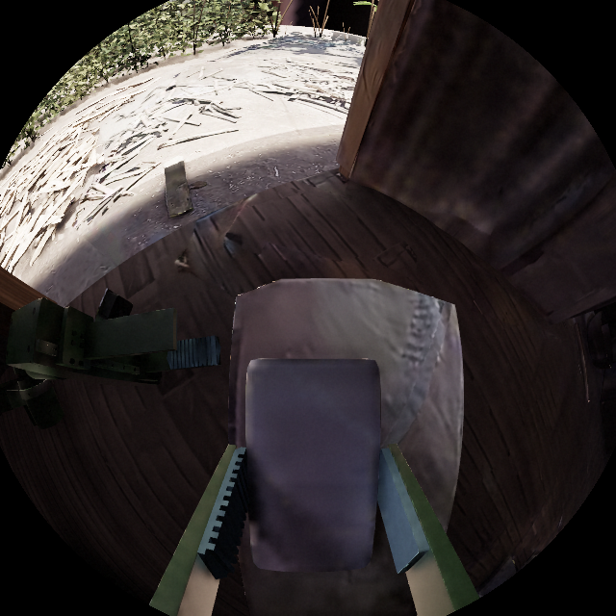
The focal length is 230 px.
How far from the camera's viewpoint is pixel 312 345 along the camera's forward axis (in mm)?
135

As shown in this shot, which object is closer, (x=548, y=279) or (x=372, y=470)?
(x=372, y=470)

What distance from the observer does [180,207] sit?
2.996 feet

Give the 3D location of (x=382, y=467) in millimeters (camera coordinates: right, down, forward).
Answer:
(28, 59, 69)

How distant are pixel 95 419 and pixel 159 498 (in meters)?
0.140

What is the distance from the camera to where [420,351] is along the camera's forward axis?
133 mm

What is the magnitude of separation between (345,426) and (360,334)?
0.068 metres

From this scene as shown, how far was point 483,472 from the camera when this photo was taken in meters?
0.241

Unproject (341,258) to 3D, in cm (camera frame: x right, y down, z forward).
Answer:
(4.9, -7.3, 33.4)

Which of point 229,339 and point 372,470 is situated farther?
point 229,339

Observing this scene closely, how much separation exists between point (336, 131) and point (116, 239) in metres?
1.572

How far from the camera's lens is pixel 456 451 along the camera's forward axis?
0.110 metres

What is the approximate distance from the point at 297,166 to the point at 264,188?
0.270 metres

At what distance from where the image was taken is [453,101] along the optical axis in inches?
6.50

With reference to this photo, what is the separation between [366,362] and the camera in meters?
0.084

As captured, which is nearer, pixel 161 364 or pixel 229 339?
pixel 161 364

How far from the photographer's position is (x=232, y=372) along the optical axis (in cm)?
12.9
